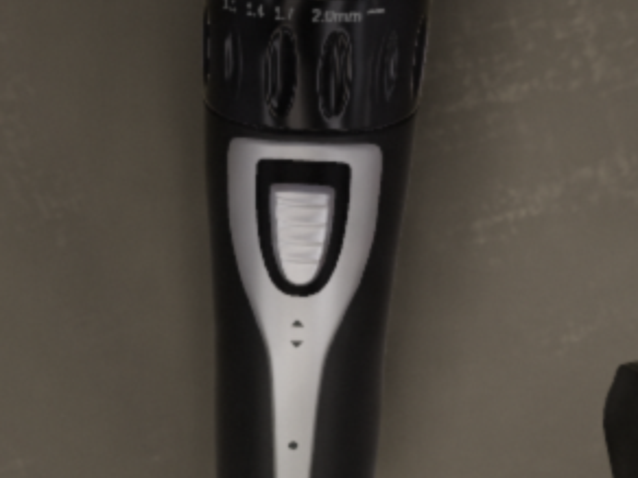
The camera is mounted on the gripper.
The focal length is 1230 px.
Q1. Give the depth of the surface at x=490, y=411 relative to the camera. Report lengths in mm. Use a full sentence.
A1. Along the camera's viewing axis, the surface at x=490, y=411 is 260 mm out.

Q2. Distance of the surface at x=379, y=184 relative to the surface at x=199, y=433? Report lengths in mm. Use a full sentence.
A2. As the crow flies, the surface at x=199, y=433 to the surface at x=379, y=184 is 92 mm.

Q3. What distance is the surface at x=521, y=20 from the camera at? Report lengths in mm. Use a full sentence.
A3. From the viewpoint of this photo, the surface at x=521, y=20 is 222 mm away.

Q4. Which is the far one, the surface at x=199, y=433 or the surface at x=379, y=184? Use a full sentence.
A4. When the surface at x=199, y=433 and the surface at x=379, y=184 are compared by camera distance, the farther is the surface at x=199, y=433.

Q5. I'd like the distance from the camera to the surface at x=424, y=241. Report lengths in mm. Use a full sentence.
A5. In camera coordinates, the surface at x=424, y=241 has a depth of 242 mm.

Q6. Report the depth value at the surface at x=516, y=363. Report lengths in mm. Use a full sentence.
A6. Looking through the camera, the surface at x=516, y=363 is about 254 mm away.

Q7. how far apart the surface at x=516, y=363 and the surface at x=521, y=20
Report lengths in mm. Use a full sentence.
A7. Taking depth into account, the surface at x=516, y=363 and the surface at x=521, y=20 are 72 mm apart.

